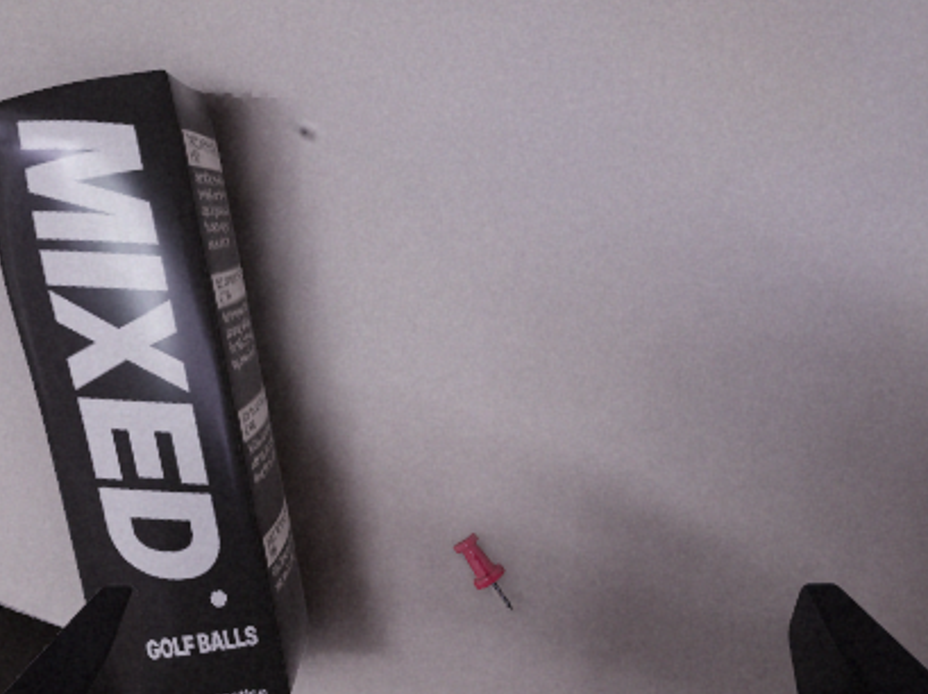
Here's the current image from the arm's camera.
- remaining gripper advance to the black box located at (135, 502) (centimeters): 7.8
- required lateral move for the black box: left
